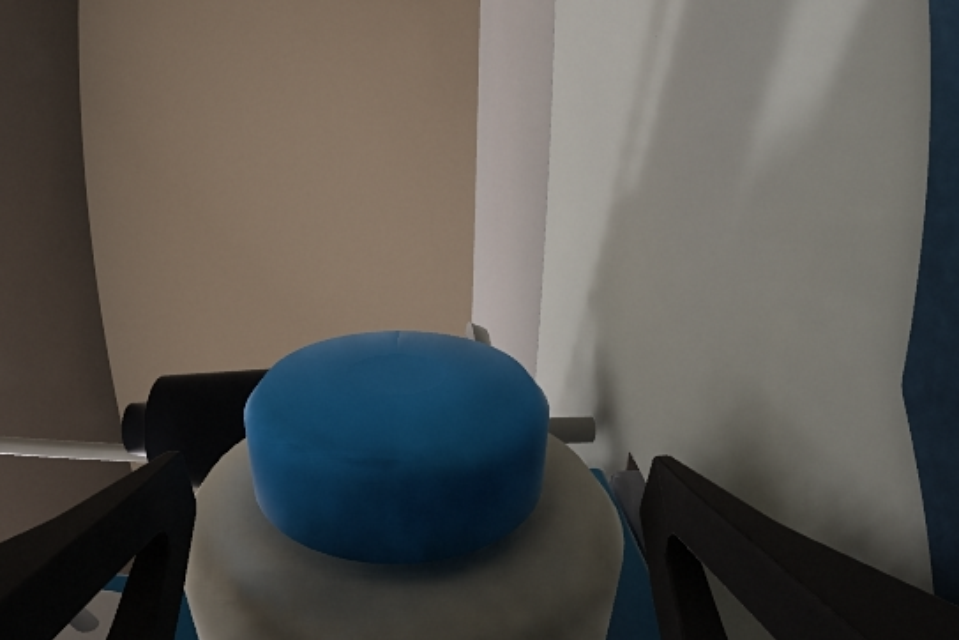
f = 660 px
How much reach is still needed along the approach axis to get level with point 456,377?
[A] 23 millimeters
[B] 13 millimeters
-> A
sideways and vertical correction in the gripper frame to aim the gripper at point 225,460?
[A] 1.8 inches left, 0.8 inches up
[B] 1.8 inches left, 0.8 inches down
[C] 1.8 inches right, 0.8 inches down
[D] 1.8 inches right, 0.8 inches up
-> B
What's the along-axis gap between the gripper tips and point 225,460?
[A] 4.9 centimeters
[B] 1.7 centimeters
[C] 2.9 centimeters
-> C
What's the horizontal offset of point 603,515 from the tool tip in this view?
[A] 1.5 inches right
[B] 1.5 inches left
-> A
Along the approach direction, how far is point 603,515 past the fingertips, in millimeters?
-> 9 millimeters
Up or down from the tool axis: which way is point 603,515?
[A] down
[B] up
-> A
